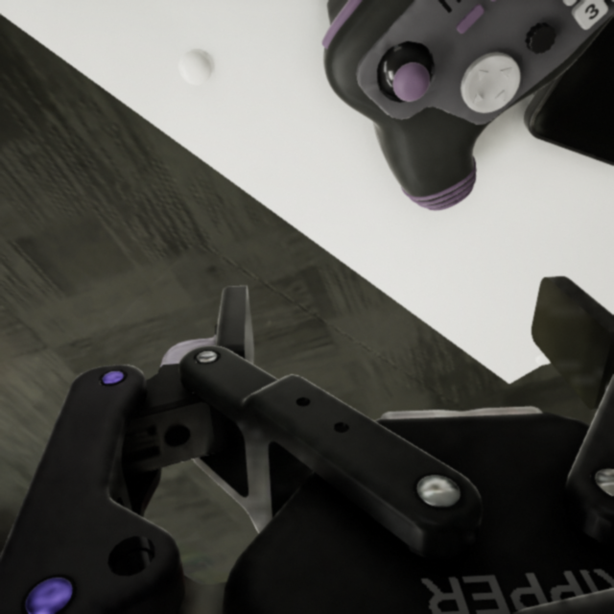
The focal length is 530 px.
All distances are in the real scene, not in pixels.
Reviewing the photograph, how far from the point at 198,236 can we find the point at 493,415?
38.13 inches

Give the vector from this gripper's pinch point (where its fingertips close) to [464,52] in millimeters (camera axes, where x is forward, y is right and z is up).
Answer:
(16, 30, 85)

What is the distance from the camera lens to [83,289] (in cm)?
109.1

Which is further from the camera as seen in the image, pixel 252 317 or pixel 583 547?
pixel 252 317

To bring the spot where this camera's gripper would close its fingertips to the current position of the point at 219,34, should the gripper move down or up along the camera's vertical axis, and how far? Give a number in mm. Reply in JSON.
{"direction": "up", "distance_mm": 107}

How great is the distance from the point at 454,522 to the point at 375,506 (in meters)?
0.01

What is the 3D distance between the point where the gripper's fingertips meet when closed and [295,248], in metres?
0.90

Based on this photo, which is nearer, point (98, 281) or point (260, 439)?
point (260, 439)

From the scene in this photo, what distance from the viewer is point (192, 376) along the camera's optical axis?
0.11 metres

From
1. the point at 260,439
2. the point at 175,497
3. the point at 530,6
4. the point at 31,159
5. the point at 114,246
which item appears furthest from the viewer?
the point at 175,497

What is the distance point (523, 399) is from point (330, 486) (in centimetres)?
153.4

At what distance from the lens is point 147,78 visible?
0.23m

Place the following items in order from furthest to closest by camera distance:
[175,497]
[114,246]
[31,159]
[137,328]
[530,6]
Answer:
1. [175,497]
2. [137,328]
3. [114,246]
4. [31,159]
5. [530,6]

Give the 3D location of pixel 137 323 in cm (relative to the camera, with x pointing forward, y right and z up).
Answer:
(117.0, -37.4, -3.7)

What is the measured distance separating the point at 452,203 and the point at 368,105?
6.8cm

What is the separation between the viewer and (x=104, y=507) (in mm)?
76

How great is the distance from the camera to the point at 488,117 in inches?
7.99

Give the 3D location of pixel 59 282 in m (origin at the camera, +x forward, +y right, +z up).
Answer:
(1.075, -0.504, 0.050)

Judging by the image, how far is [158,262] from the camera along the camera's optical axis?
1058mm

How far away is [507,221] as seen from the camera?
292mm

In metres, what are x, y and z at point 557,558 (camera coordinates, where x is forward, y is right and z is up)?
(0.070, 0.033, -0.033)

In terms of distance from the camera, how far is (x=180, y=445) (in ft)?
0.37

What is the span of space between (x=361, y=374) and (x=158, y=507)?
0.89 metres

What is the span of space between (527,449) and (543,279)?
82 millimetres

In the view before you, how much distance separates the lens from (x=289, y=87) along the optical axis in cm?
23.4

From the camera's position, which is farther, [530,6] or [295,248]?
[295,248]

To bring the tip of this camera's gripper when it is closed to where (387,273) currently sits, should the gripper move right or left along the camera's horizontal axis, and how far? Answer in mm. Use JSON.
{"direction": "right", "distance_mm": 21}
